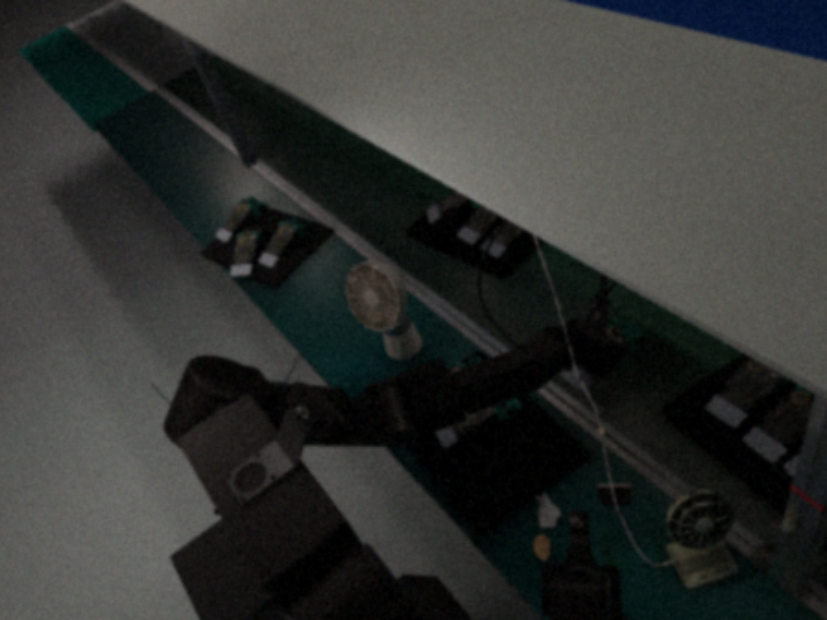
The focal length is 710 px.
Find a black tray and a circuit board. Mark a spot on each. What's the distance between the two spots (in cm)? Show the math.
Black tray: pixel (499, 464), depth ≈ 133.9 cm
Circuit board: pixel (244, 209), depth ≈ 211.3 cm
Offset in the image plane ≈ 89.1 cm
Depth offset = 211.3 - 133.9 = 77.4 cm
Total distance = √(offset in the image plane² + depth offset²) = √(89.1² + 77.4²) = 118.0 cm
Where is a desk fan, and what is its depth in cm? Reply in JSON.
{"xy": [698, 510], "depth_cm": 101.0}
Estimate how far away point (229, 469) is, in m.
0.856
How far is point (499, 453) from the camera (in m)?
1.355
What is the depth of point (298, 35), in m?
1.653
